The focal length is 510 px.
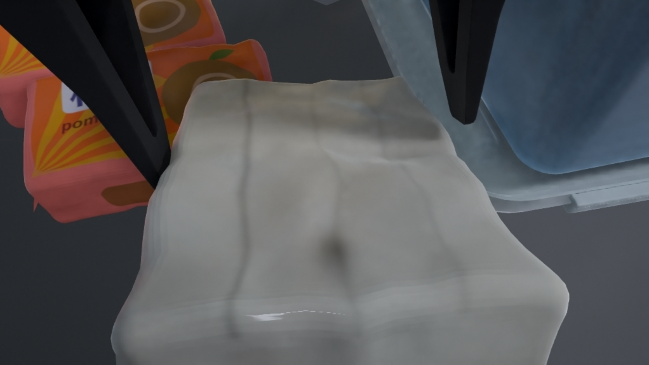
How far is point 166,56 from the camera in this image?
23.8cm

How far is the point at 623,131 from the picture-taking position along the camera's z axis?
0.21 meters

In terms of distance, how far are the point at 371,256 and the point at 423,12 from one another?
24.5cm

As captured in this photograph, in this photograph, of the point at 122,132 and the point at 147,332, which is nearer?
the point at 147,332

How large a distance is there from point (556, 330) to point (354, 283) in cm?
4.2

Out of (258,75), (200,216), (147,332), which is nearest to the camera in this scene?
(147,332)

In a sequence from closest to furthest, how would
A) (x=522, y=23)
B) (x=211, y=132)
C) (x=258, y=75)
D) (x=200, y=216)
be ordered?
(x=200, y=216) → (x=211, y=132) → (x=522, y=23) → (x=258, y=75)

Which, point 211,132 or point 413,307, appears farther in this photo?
point 211,132

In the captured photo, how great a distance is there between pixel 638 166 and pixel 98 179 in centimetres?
25.0

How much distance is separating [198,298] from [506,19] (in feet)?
0.61

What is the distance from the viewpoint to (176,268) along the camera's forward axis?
0.10m

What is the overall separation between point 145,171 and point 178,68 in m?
0.11

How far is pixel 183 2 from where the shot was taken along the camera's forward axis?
0.862 ft

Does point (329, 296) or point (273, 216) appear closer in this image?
point (329, 296)

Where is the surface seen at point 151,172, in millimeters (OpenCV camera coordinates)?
(-48, -3, 141)

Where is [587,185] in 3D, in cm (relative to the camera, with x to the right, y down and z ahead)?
(12.4, 0.1, 24.1)

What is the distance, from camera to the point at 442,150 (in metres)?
0.15

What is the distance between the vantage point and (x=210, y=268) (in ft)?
0.32

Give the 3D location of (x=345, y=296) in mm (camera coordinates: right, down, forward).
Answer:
(4, 20, 92)

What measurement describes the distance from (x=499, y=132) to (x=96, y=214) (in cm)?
19.8

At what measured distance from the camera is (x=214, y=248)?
10.6 cm

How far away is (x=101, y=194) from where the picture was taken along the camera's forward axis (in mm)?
212

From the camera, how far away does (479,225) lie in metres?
0.11
